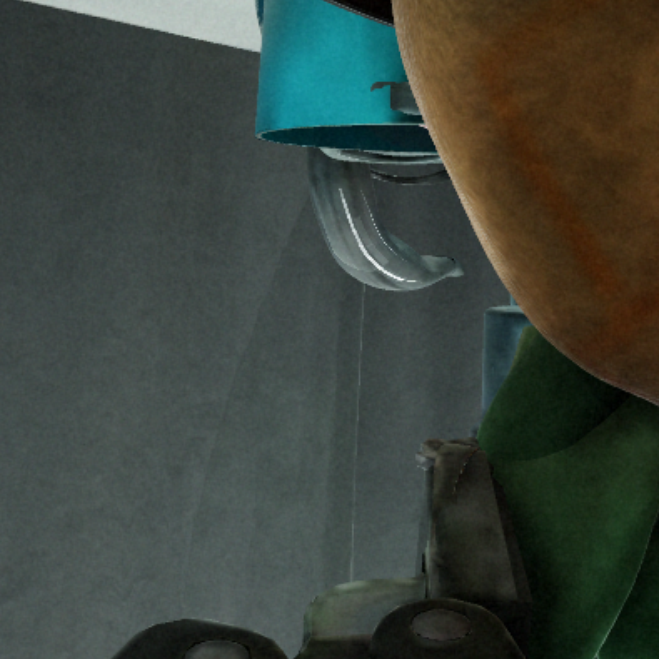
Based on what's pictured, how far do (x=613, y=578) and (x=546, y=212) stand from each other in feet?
0.124

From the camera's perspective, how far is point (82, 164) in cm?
133.6

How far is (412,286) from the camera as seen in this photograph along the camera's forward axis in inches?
21.82

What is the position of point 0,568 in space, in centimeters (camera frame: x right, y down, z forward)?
(-28.1, 20.4, 128.4)

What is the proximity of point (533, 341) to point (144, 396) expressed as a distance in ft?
4.273

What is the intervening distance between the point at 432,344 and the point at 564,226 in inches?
72.14

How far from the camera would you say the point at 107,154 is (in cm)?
137.3

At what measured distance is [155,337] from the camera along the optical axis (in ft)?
4.796

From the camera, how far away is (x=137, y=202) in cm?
141.8

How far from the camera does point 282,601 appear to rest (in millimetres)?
1665

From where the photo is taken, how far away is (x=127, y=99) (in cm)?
139.3

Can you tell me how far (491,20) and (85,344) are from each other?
1.268m

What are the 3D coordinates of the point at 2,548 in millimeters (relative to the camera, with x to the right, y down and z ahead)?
(-280, 187, 1284)

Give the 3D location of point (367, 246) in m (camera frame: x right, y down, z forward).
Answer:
(0.013, -0.029, 0.527)

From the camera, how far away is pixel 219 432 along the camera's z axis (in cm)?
157.2

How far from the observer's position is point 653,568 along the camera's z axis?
5.96 inches

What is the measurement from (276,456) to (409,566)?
36.7cm

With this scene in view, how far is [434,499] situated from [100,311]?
1.251m
